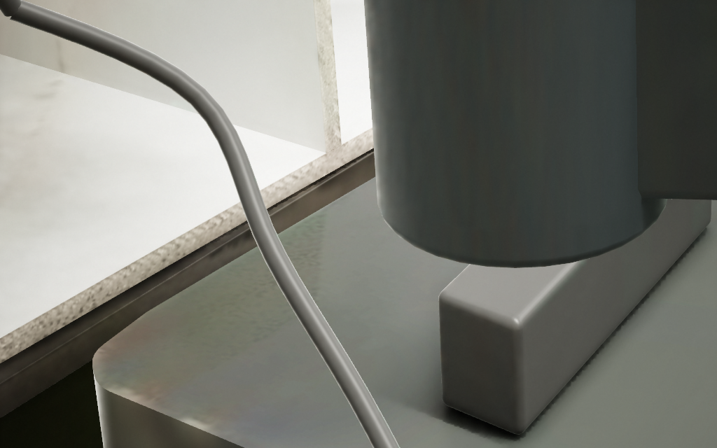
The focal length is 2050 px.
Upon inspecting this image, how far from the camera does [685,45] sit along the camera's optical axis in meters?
0.204

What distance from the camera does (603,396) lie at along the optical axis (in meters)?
0.417

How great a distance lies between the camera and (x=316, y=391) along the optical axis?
42.5 centimetres

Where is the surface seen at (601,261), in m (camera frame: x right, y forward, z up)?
(0.050, 0.423, -0.008)

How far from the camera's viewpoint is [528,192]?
208 mm

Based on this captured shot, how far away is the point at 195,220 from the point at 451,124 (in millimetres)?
851

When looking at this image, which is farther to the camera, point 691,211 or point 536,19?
point 691,211

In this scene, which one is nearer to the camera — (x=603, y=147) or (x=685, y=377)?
(x=603, y=147)

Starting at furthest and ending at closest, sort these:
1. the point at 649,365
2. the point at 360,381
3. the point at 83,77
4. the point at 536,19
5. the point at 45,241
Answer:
the point at 83,77 > the point at 45,241 > the point at 649,365 > the point at 360,381 > the point at 536,19

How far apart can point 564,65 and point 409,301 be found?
0.847ft

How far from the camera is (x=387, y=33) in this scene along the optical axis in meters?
0.208

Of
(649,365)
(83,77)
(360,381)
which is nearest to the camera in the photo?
(360,381)

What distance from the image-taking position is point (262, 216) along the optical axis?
381 mm

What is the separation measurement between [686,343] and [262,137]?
2.351 feet

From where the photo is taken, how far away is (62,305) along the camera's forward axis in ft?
3.233

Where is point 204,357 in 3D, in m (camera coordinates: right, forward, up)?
(-0.033, 0.441, -0.029)

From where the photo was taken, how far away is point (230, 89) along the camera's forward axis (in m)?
1.144

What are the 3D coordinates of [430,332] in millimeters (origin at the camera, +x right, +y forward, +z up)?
(16, 445, -23)

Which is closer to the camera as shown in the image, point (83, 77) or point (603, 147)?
point (603, 147)

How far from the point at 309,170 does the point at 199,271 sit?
9.6 cm

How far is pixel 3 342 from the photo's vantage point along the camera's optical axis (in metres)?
0.961

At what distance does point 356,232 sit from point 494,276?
8.6 centimetres

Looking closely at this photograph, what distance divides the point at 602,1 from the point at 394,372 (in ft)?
0.777
